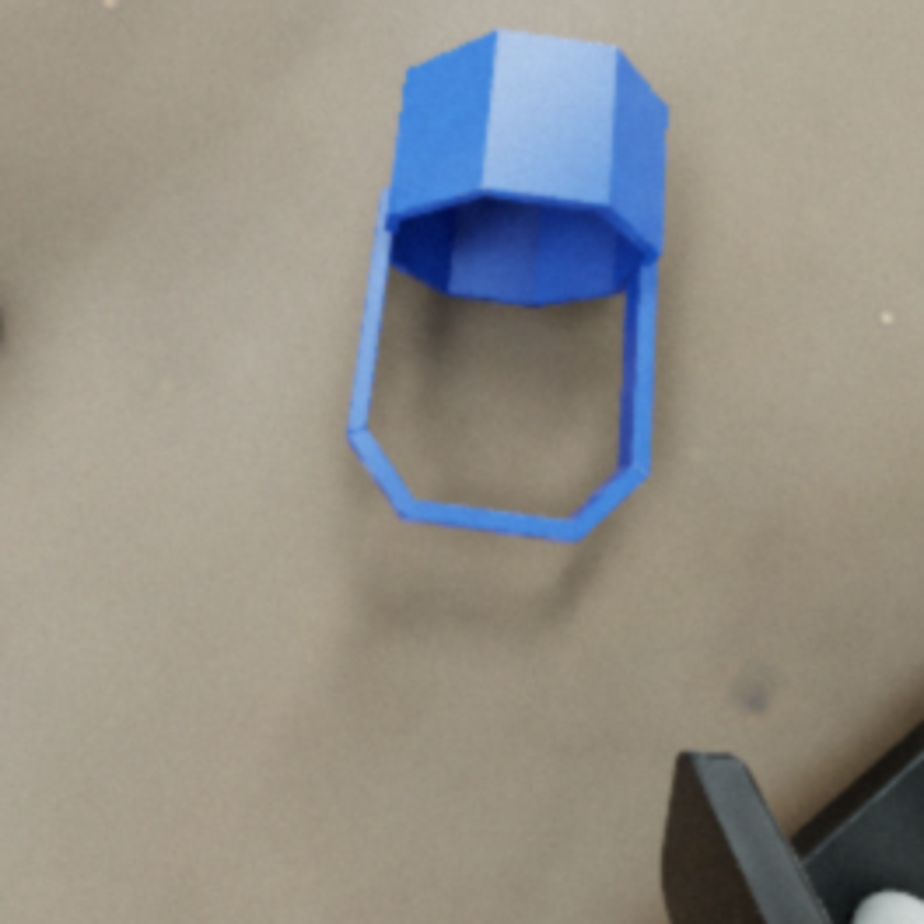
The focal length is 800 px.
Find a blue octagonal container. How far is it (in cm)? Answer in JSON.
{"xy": [551, 155], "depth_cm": 16.1}
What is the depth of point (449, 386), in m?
0.212
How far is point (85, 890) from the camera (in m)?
0.177
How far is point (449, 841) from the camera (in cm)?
18.3
